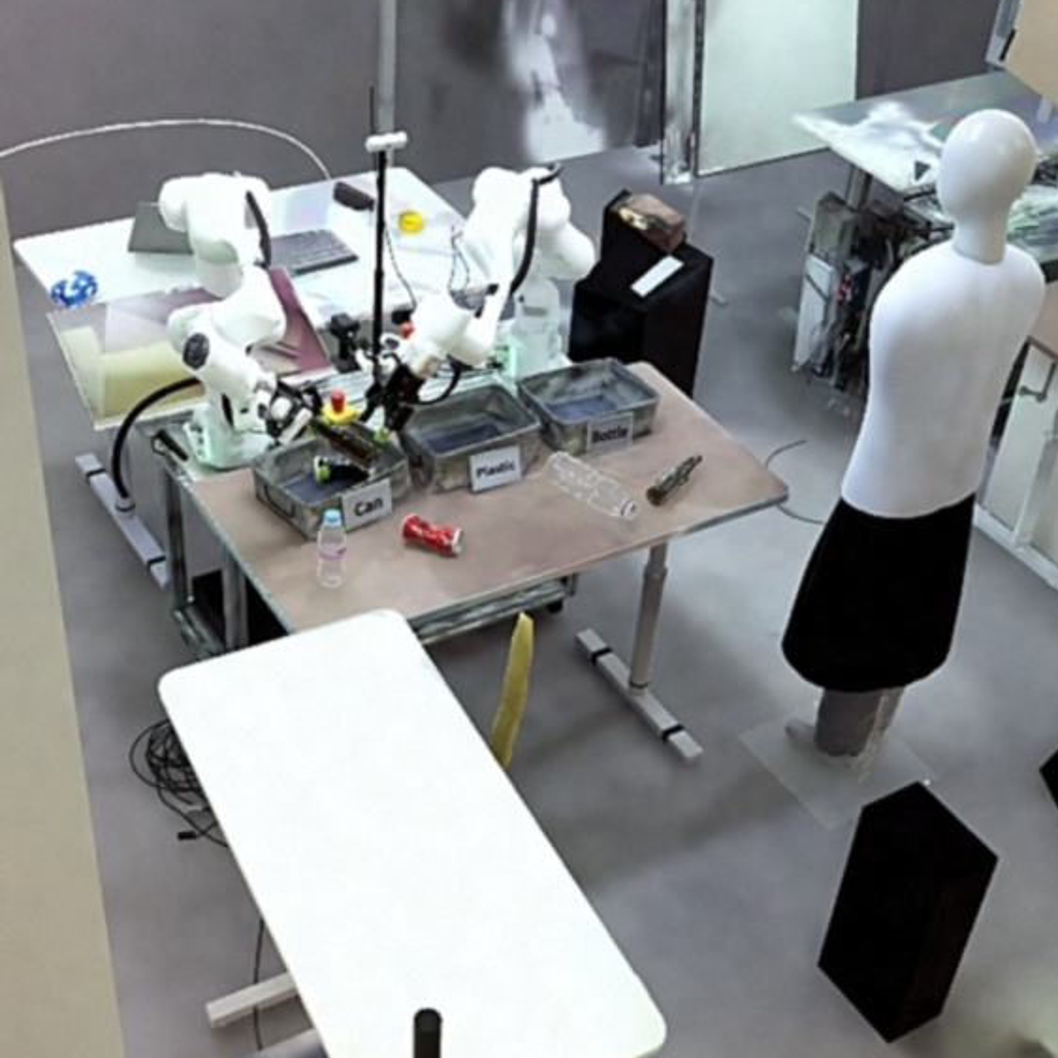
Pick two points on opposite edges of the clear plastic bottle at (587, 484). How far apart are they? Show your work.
Actual span ≈ 23.6 cm
Endpoints: (547, 460), (636, 513)
Span in the image = √((636 − 547)² + (513 − 460)²) = 104 px
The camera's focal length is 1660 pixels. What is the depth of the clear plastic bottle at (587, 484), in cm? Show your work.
Depth = focal length × actual span ÷ span in the image = 1660 × 23.6 ÷ 104 = 376.7 cm
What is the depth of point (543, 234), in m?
3.71
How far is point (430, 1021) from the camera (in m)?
2.17
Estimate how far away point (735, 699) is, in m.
4.49
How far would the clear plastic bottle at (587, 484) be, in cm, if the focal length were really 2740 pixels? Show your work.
Depth = focal length × actual span ÷ span in the image = 2740 × 23.6 ÷ 104 = 621.8 cm
